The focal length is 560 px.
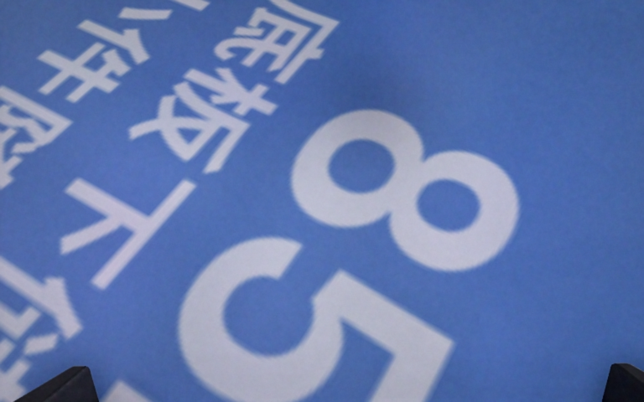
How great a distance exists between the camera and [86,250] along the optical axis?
0.131 m

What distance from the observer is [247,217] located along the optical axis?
0.442 feet

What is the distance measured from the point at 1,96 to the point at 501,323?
14.9 centimetres

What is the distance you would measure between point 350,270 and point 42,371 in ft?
0.224

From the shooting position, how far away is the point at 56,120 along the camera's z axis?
155 millimetres

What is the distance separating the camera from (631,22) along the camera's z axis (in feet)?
0.556

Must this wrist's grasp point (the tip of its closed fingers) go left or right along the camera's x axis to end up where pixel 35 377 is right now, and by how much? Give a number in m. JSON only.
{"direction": "left", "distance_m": 0.064}

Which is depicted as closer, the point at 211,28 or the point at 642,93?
the point at 642,93

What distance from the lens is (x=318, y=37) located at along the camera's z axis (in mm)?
171

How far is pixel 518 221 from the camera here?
13.1cm

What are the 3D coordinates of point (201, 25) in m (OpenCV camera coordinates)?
(-0.038, -0.056, 0.176)

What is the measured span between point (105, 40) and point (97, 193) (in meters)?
0.060

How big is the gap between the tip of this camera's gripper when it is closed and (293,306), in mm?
22

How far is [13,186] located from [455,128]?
0.116 m

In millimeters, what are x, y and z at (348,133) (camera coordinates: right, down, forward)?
(7, -18, 148)

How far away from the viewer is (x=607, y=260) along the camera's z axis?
0.125 meters

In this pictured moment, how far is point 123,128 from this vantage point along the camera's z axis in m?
0.152

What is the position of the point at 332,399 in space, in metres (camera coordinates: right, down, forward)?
(0.002, 0.039, 0.110)

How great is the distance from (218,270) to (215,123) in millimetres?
45

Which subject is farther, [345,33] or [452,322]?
[345,33]

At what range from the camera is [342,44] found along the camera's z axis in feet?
0.553

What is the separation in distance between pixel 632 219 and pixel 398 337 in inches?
2.49

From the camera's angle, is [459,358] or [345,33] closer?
[459,358]

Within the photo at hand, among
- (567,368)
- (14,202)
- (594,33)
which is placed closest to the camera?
(567,368)

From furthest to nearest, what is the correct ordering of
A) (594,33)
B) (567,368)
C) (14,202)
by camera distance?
(594,33)
(14,202)
(567,368)

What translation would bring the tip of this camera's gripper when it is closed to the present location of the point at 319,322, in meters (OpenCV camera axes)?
(-0.005, -0.010, 0.011)
